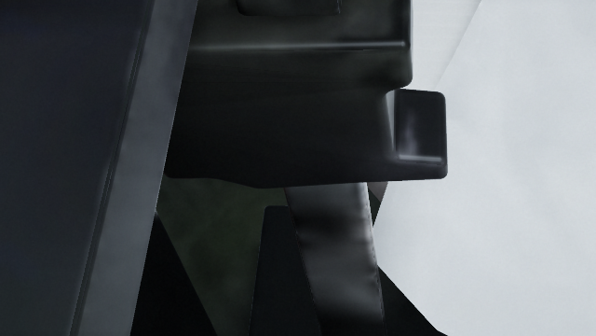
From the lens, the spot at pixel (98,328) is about 12.4 centimeters away.
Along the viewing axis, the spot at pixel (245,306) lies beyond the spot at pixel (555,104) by 80.0 centimeters.
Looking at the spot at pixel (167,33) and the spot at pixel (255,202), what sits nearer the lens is the spot at pixel (167,33).
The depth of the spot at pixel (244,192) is 116.3 centimeters.
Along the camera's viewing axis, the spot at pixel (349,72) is 18.9 centimeters out.
